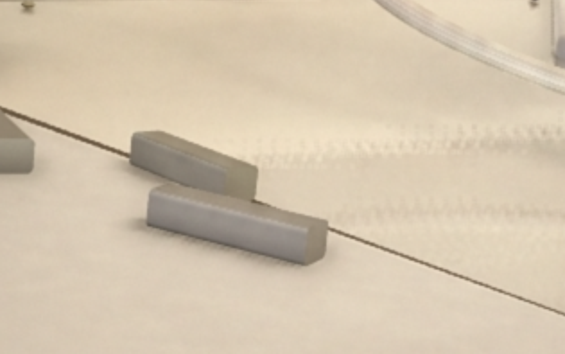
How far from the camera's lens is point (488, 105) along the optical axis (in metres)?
0.819

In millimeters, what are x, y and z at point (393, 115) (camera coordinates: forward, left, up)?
(769, -50, 28)

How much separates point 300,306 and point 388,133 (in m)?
0.276

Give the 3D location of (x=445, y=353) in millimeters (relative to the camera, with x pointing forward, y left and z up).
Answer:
(438, -42, -45)

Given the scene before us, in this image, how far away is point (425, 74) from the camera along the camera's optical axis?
2.902 ft

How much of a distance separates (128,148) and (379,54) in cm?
30.5

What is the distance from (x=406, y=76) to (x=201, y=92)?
0.141 metres

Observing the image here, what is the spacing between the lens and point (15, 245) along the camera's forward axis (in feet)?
1.605

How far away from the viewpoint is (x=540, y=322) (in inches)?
18.53

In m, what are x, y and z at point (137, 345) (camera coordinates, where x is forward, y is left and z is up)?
(0.419, 0.036, -0.041)

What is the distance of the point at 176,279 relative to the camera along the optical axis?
474mm

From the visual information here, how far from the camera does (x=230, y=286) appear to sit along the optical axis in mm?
473

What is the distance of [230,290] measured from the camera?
1.541ft

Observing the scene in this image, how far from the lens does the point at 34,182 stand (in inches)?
22.03

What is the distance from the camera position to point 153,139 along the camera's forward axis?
58.5 cm

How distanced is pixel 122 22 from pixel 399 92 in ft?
0.642
